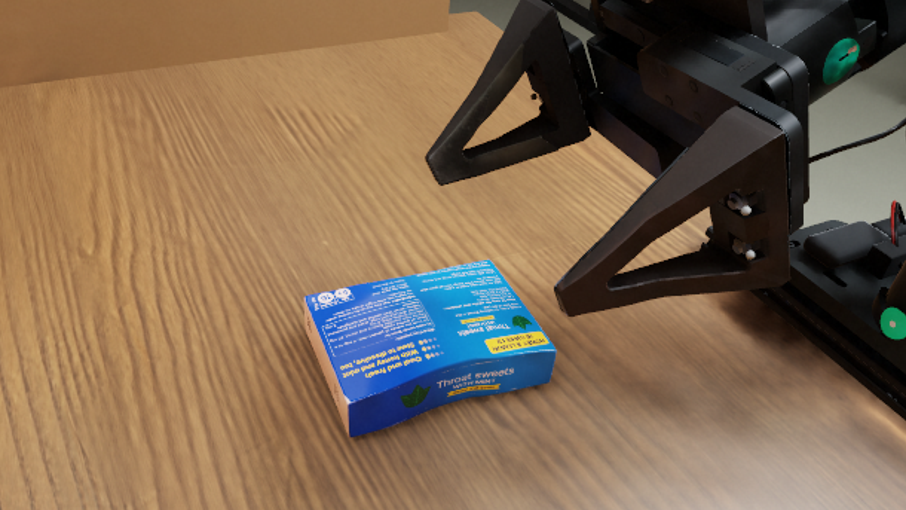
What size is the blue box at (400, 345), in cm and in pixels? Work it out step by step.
Physical span ≈ 11.3 cm
Opposite edges: (322, 368), (528, 310)
Span in the image = √((528 − 322)² + (368 − 310)²) = 214 px
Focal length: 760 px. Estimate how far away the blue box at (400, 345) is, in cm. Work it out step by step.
Depth = focal length × physical span ÷ span in the image = 760 × 11.3 ÷ 214 = 40.1 cm
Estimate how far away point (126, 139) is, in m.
0.570
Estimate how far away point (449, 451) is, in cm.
37.1
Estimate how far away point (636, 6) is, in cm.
29.3
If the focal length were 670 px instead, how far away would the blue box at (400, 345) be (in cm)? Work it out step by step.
Depth = focal length × physical span ÷ span in the image = 670 × 11.3 ÷ 214 = 35.4 cm
